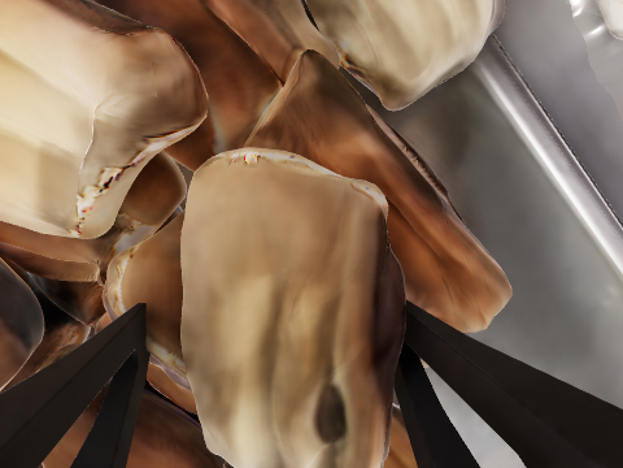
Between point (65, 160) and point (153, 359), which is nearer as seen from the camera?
point (65, 160)

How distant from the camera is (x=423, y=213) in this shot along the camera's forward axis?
0.116 meters

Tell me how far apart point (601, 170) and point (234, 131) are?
22.0 cm

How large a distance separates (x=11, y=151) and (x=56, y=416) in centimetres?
6.4

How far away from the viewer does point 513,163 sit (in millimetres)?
206

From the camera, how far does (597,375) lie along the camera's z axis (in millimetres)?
232

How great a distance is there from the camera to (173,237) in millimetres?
114

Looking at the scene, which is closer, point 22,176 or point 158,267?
point 22,176

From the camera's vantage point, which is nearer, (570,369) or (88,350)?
(88,350)

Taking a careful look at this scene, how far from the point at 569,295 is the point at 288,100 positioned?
0.214m

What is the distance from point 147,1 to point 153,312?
0.295 ft

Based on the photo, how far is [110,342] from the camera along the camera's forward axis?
7.8 cm

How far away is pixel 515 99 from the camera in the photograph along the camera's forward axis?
7.79 inches

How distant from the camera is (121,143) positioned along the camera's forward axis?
79 mm

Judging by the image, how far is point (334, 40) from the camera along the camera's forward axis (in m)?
0.149

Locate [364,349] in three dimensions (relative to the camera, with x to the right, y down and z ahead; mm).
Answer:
(13, 31, 92)

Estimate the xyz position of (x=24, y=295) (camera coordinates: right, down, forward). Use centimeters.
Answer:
(-11.2, 2.4, 11.8)

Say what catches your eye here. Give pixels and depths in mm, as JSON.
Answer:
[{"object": "bun", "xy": [258, 271], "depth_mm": 87}]
